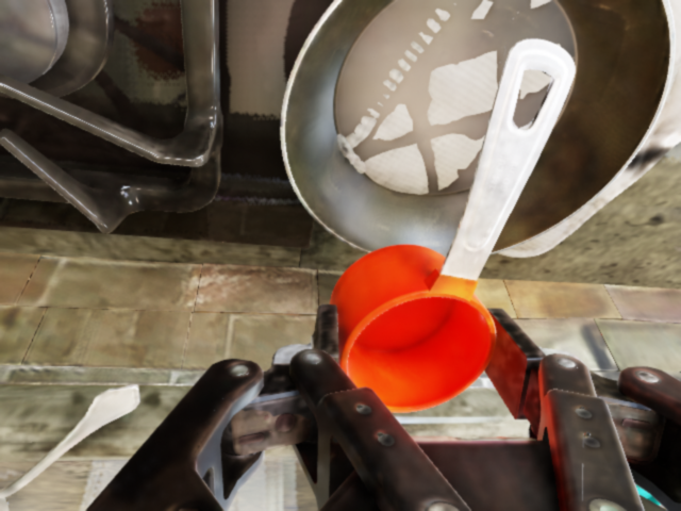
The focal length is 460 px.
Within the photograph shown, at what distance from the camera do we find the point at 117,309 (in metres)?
0.336

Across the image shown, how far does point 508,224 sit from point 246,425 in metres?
0.255

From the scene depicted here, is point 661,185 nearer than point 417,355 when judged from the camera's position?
No

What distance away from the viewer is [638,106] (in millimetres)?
249

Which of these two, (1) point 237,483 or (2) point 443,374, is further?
(2) point 443,374

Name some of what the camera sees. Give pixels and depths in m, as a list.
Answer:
- stovetop grate (200, 185): 0.278 m
- metal spoon (108, 402): 0.199 m
- measuring cup (414, 295): 0.137 m

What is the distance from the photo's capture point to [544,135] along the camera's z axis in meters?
0.122

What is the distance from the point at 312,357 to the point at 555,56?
0.098 m

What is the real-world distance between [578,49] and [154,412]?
0.297 metres

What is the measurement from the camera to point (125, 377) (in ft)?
0.946

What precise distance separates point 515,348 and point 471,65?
0.179m

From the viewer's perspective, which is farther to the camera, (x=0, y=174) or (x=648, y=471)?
(x=0, y=174)

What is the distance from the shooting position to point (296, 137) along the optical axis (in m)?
0.254

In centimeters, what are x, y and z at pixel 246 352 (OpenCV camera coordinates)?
(-6.8, 7.0, 32.8)

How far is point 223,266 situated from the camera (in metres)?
0.377

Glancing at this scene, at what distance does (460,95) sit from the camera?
26.8 cm

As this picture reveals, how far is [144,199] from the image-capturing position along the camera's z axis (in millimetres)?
283

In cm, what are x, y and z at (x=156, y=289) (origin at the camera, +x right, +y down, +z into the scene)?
(-14.2, 2.6, 35.3)
